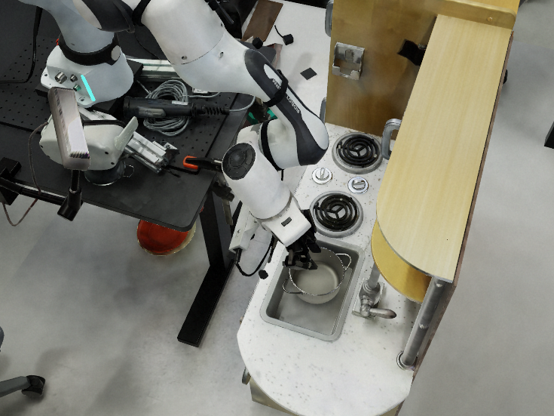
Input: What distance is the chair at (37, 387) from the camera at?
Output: Close to 1.88 meters.
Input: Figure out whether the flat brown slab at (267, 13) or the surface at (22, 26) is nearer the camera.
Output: The closer one is the surface at (22, 26).
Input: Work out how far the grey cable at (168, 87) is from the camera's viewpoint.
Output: 1.59 meters, roughly.
